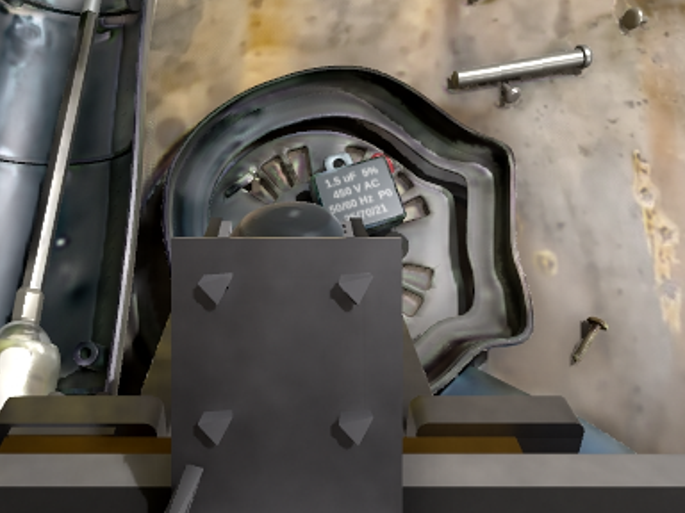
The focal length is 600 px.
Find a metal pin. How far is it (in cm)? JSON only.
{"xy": [509, 68], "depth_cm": 24.0}
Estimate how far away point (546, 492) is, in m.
0.08
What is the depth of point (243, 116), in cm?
22.5
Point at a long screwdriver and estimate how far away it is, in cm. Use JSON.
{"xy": [9, 364], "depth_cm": 17.6}
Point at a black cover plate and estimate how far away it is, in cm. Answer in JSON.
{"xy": [189, 211], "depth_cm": 21.0}
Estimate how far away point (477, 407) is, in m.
0.10
